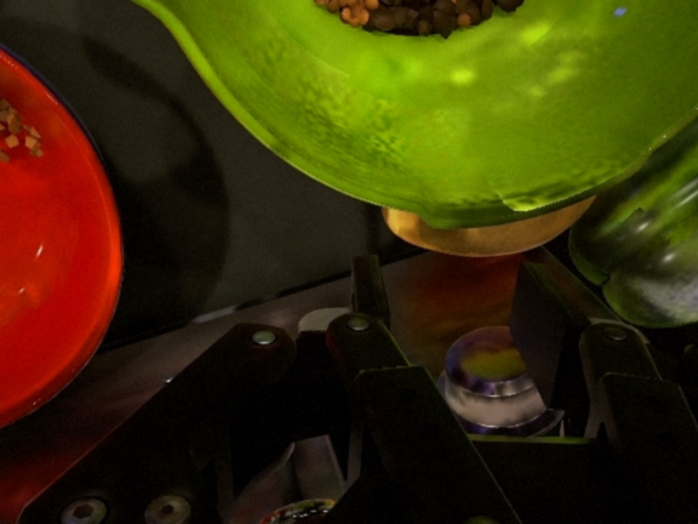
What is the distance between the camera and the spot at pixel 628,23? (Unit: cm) The z-distance from the camera to the spot at pixel 628,23 is 21.9 centimeters.
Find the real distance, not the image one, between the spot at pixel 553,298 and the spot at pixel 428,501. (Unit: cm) The estimated distance from the spot at pixel 428,501 to the spot at pixel 553,298 is 8.0 centimeters.
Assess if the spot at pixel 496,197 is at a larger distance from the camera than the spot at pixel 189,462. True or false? True.
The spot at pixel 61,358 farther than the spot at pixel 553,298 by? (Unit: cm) The depth of the spot at pixel 61,358 exceeds that of the spot at pixel 553,298 by 7.2 centimeters.
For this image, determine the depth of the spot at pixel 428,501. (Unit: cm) The spot at pixel 428,501 is at a depth of 7.5 centimeters.
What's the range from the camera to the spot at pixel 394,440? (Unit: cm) The spot at pixel 394,440 sits 8.5 centimeters from the camera.
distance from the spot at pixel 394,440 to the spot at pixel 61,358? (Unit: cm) The segment joining the spot at pixel 394,440 and the spot at pixel 61,358 has a length of 16.7 centimeters.
